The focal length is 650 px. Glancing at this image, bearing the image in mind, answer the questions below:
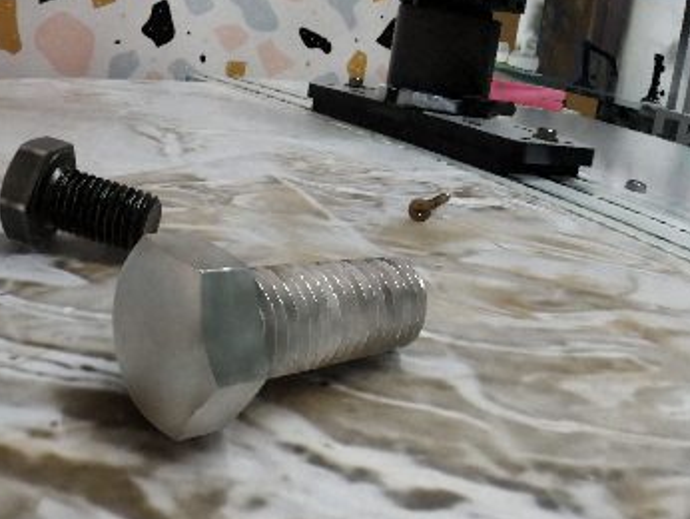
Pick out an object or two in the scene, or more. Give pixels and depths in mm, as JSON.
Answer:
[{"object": "silver screw", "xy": [224, 328], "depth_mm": 74}]

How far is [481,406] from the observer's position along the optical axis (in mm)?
99

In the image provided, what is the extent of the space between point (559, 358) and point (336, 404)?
0.048m

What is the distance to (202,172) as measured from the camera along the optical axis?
222mm

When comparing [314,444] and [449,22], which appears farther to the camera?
[449,22]

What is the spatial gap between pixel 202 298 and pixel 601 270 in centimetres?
13.7

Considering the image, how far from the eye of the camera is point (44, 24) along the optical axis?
1.717 ft

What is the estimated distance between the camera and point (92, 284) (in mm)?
123

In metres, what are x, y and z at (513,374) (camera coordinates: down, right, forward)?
(0.020, 0.029, 0.111)

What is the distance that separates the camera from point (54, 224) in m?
0.135

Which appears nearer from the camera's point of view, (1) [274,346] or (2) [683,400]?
(1) [274,346]

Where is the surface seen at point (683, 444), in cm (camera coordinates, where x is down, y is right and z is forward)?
(3.0, 5.4, 9.3)

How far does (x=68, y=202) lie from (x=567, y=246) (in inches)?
5.66

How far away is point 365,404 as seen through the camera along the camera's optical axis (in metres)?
0.096

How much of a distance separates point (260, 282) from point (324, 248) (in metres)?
0.075

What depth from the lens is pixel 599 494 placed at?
0.080 m

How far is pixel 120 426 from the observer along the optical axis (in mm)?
82

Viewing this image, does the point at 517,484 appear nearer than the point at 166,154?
Yes
